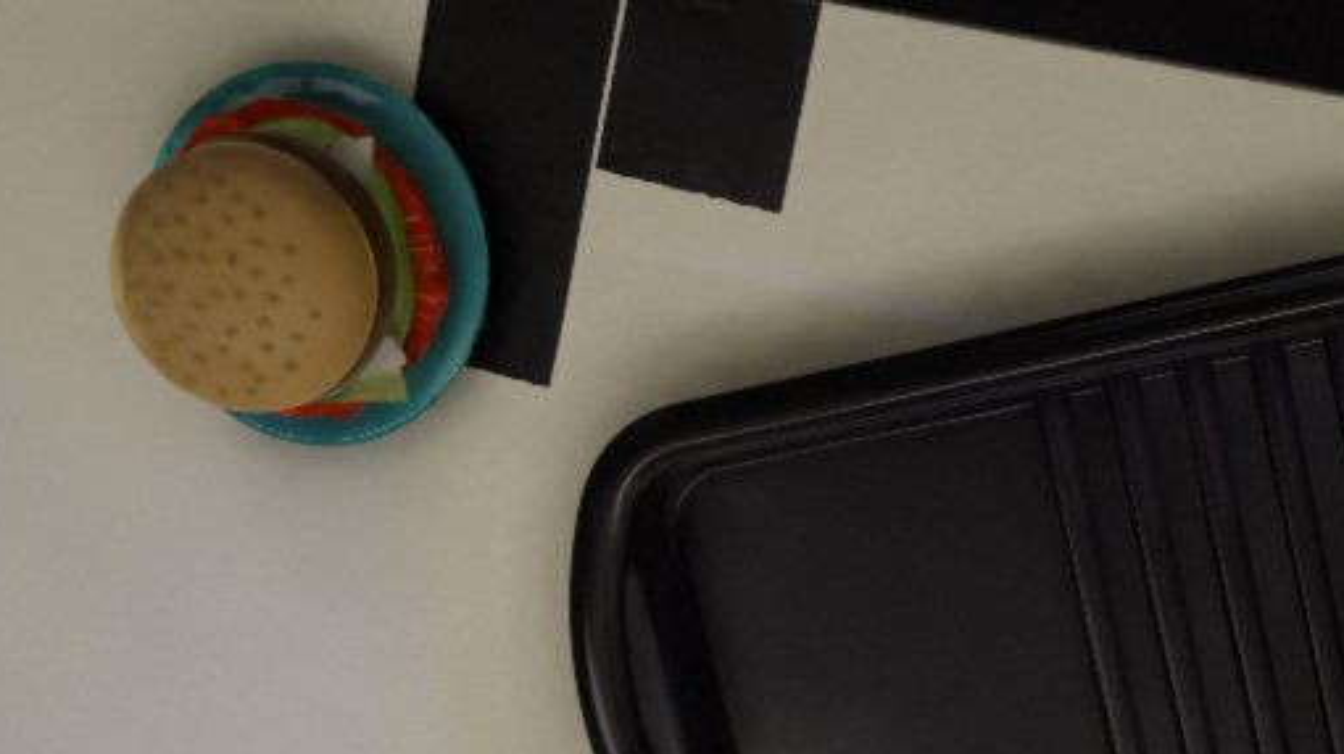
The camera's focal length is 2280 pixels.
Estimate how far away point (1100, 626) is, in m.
0.567
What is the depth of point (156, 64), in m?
0.604
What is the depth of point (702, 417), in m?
0.555
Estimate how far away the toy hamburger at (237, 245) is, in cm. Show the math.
Actual size ≈ 8.2 cm
Edges: (125, 203), (439, 320)
Size in pixels = √((439 − 125)² + (320 − 203)²) = 335 px
Distance = focal length × actual size / size in pixels = 2280 × 8.2 / 335 = 55.8 cm
